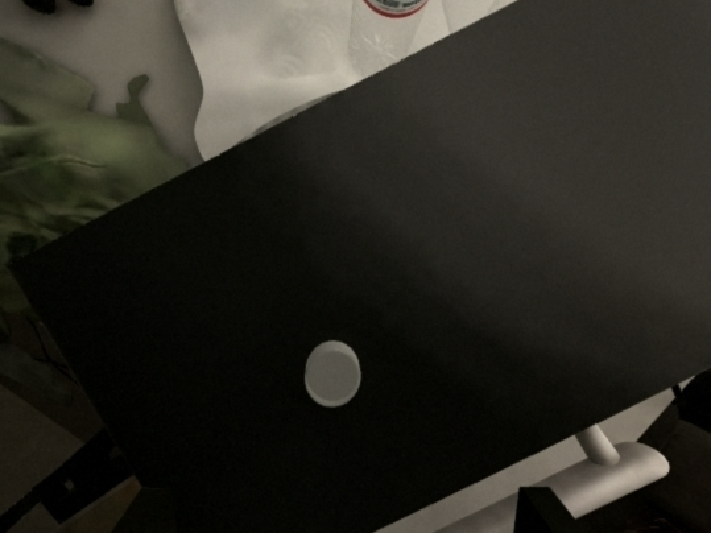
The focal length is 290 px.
distance from camera to the white bottle lid at (342, 364)? Answer in a sentence. -> Looking through the camera, the white bottle lid at (342, 364) is about 134 mm away.
Who's farther from the camera here, the point at (41, 532) or the point at (348, 260)? Answer in a sentence. -> Seen from the camera, of the point at (41, 532) and the point at (348, 260) the further one is the point at (41, 532).
Would the point at (486, 224) be more than 200 mm from the camera in this shot? -> No
When you look at this picture and think about how far things are from the camera, which would you say is nearer, the point at (112, 74) or the point at (144, 261)? Answer in a sentence. -> When the point at (112, 74) and the point at (144, 261) are compared by distance to the camera, the closer is the point at (144, 261).
need distance the point at (534, 194) to the white bottle lid at (342, 364)
Answer in a sentence. -> Between the point at (534, 194) and the white bottle lid at (342, 364), the distance is 119 mm.
